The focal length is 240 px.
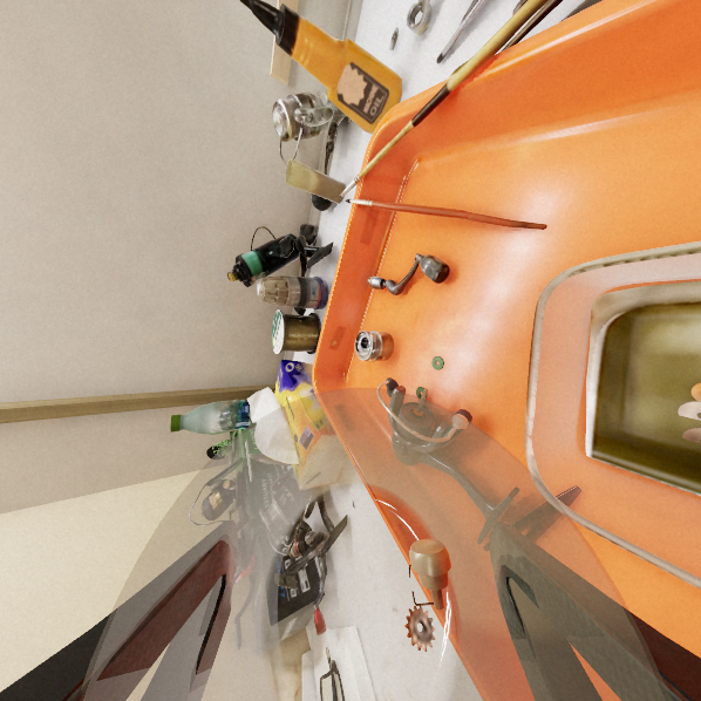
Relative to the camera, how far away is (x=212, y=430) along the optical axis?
465 millimetres

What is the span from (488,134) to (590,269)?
0.135 meters

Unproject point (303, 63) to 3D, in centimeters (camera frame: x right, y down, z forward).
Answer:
(-4.4, -27.3, 21.1)

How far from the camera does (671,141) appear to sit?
9.9 cm

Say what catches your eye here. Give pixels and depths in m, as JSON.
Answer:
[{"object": "orange oil bottle", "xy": [347, 84], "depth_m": 0.227}, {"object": "long yellow brush", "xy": [491, 45], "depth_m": 0.114}, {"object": "silver fishing reel", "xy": [301, 111], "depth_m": 0.284}, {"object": "black spinning reel", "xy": [271, 261], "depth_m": 0.349}]

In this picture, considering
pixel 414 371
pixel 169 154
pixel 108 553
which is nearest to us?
pixel 414 371

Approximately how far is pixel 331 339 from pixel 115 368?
1.452ft

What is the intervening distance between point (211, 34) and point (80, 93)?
0.183 m

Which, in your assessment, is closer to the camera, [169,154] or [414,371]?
[414,371]

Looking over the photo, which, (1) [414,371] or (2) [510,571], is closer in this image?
(2) [510,571]

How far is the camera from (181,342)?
1.563 ft

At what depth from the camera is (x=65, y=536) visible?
482 mm

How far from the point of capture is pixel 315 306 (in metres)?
0.384

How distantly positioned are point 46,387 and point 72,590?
35.2 centimetres

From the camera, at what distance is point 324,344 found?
0.304m

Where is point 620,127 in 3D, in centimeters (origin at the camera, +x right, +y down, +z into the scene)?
(13.3, -11.1, 11.1)

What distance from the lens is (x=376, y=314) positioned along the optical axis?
273 mm

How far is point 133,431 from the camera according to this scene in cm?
52.3
